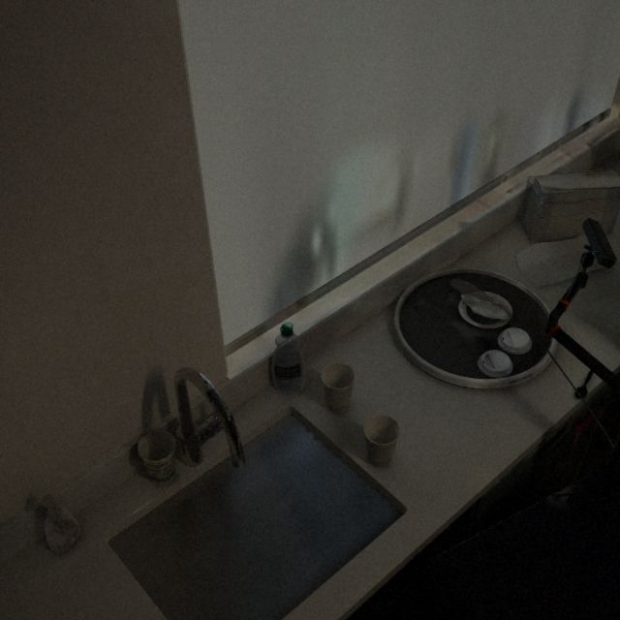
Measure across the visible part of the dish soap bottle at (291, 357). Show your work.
Actual size ≈ 7.7 cm
Edges: (273, 357), (303, 357)
Apparent size = 303 - 273 = 30 px
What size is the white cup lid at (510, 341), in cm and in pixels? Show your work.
Actual size ≈ 9.0 cm
Edges: (497, 341), (531, 341)
Apparent size = 531 - 497 = 34 px
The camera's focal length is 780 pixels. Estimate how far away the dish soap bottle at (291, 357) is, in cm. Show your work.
Distance = focal length * actual size / apparent size = 780 * 7.7 / 30 = 200.2 cm
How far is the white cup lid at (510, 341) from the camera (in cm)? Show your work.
Distance = focal length * actual size / apparent size = 780 * 9.0 / 34 = 206.5 cm
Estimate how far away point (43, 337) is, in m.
1.50
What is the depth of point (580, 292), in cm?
233.1
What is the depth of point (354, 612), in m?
1.72
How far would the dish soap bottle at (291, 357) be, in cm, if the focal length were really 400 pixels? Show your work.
Distance = focal length * actual size / apparent size = 400 * 7.7 / 30 = 102.7 cm
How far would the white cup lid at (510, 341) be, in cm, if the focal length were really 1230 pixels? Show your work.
Distance = focal length * actual size / apparent size = 1230 * 9.0 / 34 = 325.6 cm
